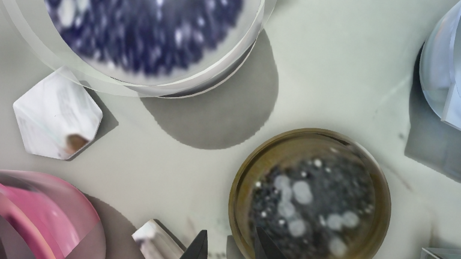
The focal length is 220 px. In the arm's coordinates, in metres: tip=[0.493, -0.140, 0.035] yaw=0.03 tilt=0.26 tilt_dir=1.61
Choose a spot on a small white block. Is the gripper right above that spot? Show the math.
Small white block: pixel (66, 117)
Going straight down, the gripper lands at: (231, 214)
Error right in the image ≈ -0.111 m
Error up in the image ≈ 0.063 m
Image right, in the arm's axes = (cos(yaw), sin(yaw)) = (cos(0.03), sin(0.03)) = (1.000, 0.030)
Image up, in the arm's axes = (-sin(yaw), cos(yaw)) = (-0.030, 1.000)
Move = error right · image right + error up · image up = -0.111 · (1.000, 0.030) + 0.063 · (-0.030, 1.000) = (-0.113, 0.060) m
Goal = tip + move = (0.493, -0.140) + (-0.113, 0.060) = (0.380, -0.080) m
Distance to move = √((-0.113)² + 0.060²) = 0.128 m
Lined up (within 0.02 m)? 0.128 ≥ 0.02, so no
